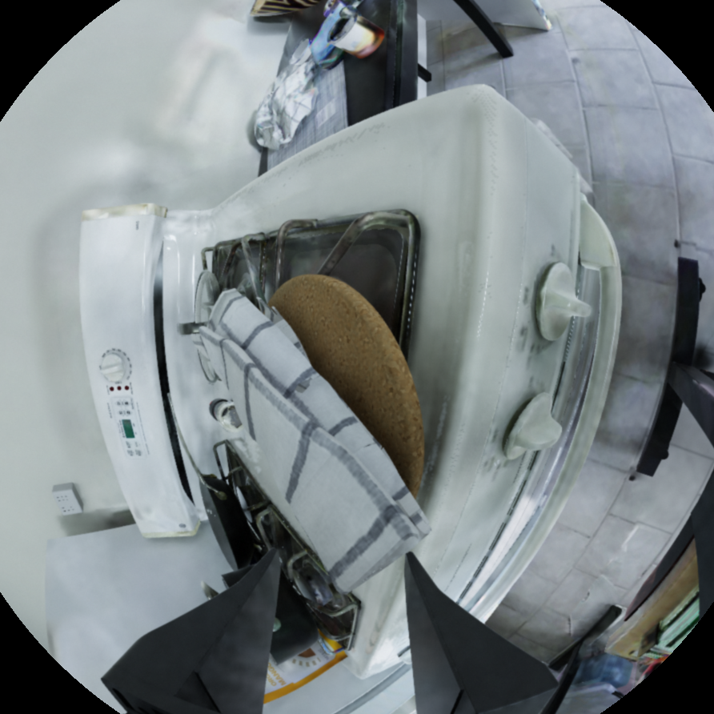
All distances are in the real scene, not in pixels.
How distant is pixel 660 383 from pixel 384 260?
38.42 inches

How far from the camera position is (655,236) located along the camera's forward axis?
50.6 centimetres

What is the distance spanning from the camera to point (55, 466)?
1.597 feet

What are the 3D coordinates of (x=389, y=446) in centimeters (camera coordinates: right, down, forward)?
(1.5, 4.1, 13.3)

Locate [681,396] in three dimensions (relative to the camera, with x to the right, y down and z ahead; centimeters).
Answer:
(66.3, 8.1, 33.7)

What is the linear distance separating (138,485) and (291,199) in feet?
2.178

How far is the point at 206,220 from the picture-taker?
1.566ft

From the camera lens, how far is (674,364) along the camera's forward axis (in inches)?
16.81

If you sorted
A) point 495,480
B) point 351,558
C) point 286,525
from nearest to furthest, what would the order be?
point 351,558
point 495,480
point 286,525

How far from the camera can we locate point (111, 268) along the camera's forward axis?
15.03 inches

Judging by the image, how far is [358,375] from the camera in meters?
0.143

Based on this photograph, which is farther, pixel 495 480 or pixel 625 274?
pixel 625 274

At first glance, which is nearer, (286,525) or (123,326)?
(286,525)

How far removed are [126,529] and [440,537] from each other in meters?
0.875

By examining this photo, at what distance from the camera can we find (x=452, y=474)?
156 mm

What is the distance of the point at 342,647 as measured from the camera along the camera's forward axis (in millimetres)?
325

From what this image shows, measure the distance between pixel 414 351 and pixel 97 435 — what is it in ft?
2.907
